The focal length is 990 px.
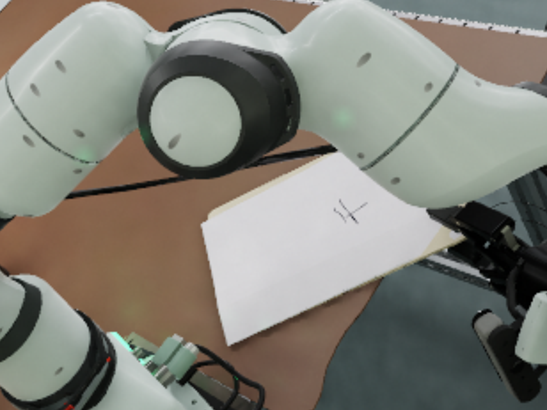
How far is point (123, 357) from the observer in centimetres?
105.1

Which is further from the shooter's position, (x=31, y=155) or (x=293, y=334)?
(x=293, y=334)

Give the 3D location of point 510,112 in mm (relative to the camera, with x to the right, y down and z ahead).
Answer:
(177, -69, 768)

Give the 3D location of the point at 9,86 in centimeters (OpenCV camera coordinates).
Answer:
(-21.7, -9.8, 80.3)

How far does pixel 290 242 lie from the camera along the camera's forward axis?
1193mm

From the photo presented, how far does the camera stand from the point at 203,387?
43.64 inches

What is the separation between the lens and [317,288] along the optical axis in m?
1.13

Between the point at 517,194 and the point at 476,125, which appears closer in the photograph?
the point at 476,125

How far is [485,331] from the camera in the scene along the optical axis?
0.93m

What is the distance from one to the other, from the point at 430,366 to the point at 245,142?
127.3 cm

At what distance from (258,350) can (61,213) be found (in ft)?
1.55

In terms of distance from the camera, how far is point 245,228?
1.24 meters

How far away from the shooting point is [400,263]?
109.7 centimetres

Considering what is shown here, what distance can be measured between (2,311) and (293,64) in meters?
0.36

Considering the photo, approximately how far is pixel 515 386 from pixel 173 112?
0.47 meters

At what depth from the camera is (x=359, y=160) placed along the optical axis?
0.78 m

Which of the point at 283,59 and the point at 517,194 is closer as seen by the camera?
the point at 283,59
